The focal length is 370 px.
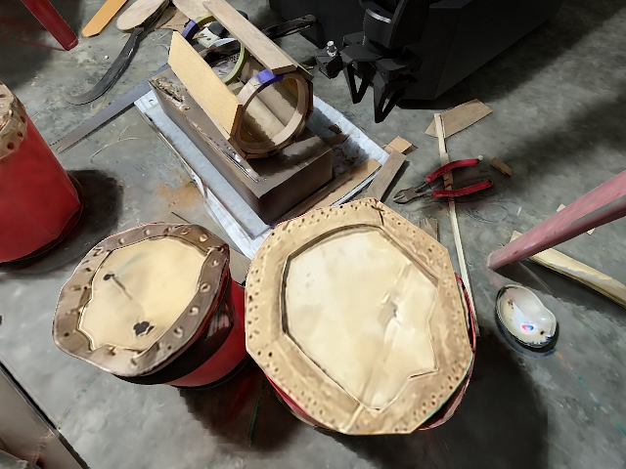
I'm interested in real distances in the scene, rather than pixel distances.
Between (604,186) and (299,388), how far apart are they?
41.3 cm

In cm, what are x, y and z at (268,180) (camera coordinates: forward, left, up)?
(67.2, 8.1, 9.8)

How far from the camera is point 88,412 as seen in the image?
59.8 centimetres

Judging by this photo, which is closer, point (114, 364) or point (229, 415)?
point (114, 364)

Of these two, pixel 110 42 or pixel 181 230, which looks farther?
pixel 110 42

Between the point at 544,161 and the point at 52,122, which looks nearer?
the point at 544,161

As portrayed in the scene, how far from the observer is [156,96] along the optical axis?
32.97 inches

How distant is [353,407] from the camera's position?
32.6cm

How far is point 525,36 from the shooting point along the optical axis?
98.6 centimetres

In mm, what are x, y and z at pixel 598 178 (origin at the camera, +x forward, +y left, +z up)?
(768, -590, 116)

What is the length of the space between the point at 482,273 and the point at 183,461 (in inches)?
23.20

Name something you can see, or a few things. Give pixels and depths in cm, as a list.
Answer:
- thin pale stick (457, 238): 71.1 cm
- hand saw (120, 103): 92.2 cm
- small red drum (138, 311): 42.1 cm
- wooden slat (378, 185): 76.3 cm
- large red drum (392, 341): 35.8 cm

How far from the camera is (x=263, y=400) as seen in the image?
596 mm

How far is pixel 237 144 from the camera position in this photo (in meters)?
0.623

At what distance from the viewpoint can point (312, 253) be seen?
0.393m

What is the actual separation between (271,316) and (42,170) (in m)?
0.542

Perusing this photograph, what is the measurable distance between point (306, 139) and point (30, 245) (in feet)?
1.829

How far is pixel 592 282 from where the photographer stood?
659 millimetres
